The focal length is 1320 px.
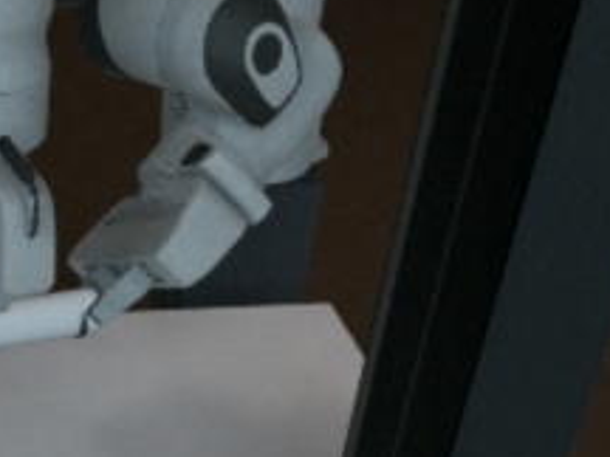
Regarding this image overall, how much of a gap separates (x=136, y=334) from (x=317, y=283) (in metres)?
1.558

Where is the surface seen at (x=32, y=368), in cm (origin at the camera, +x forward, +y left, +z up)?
(118.3, 24.7, -12.7)

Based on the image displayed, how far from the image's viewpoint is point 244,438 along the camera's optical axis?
1148mm

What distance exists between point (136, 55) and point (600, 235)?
1.920 ft

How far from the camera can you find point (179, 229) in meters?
0.930

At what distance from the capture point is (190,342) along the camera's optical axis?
49.46 inches

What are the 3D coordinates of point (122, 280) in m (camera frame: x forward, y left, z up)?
(0.969, 0.134, -0.039)

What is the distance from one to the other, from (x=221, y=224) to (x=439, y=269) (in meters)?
0.425

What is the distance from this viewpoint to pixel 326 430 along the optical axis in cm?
117.7

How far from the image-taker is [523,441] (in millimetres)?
535

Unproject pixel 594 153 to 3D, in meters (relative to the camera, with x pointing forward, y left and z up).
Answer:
(0.468, -0.098, 0.025)

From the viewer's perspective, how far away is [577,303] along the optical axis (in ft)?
1.648

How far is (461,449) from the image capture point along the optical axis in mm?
530

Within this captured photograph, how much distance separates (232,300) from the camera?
1.474 metres

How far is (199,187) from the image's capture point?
37.41 inches
